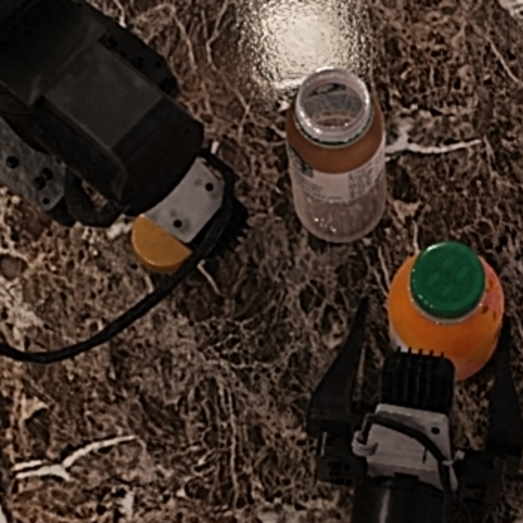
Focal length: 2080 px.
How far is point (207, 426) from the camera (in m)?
1.19
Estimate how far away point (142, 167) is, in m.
0.96
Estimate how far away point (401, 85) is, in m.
1.25
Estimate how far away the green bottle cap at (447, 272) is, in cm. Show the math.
Actual size ≈ 4.1 cm
Endpoints: (447, 241), (447, 318)
Size in the image = 318 − 241 = 77 px
Distance from the camera = focal length × actual size ÷ size in the image = 2080 × 4.1 ÷ 77 = 110.8 cm
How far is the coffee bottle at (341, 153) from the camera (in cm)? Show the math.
Actual size ≈ 5.1 cm
Endpoints: (289, 159), (384, 150)
Size in the image = √((384 − 289)² + (159 − 150)²) = 95 px
Distance from the camera = focal length × actual size ÷ size in the image = 2080 × 5.1 ÷ 95 = 111.7 cm
